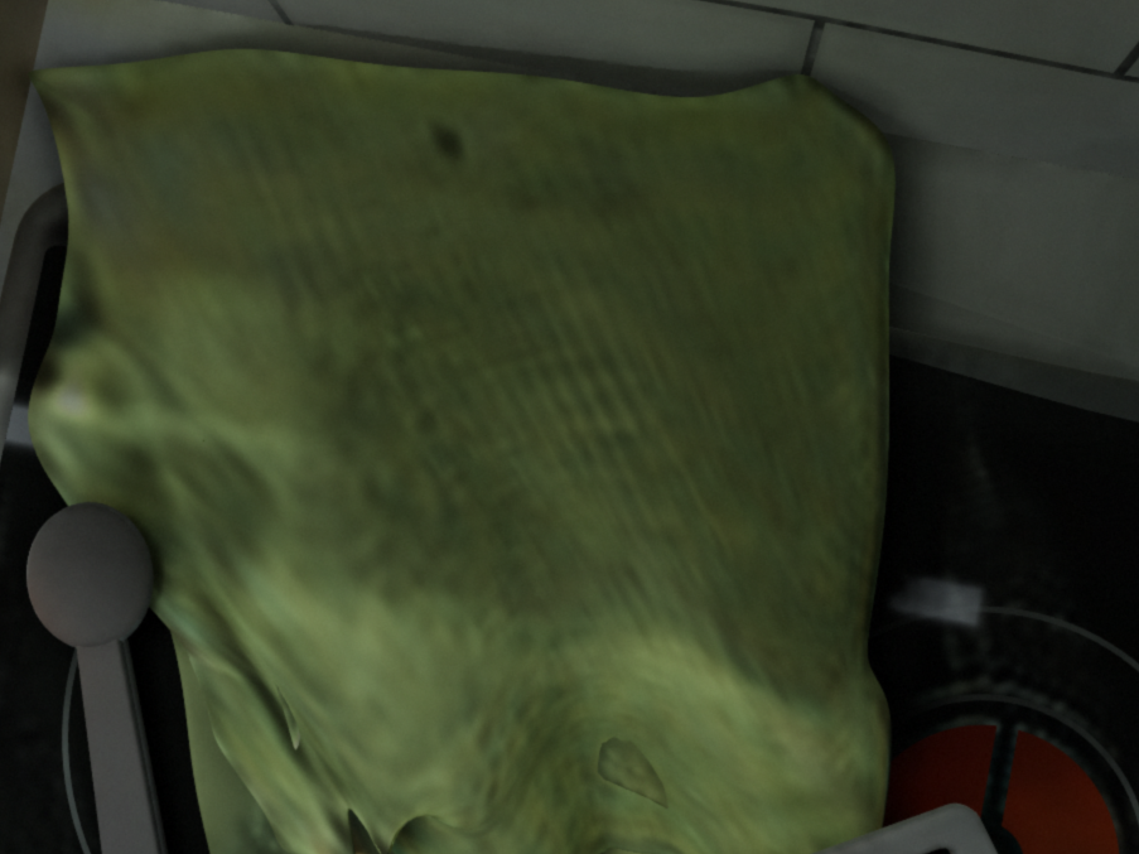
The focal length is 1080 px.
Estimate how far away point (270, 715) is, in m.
0.189
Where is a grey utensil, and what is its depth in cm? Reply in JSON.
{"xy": [101, 584], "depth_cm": 18.9}
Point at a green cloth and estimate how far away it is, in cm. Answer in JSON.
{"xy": [646, 336], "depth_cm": 18.8}
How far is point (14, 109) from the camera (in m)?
0.205
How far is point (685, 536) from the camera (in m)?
0.182
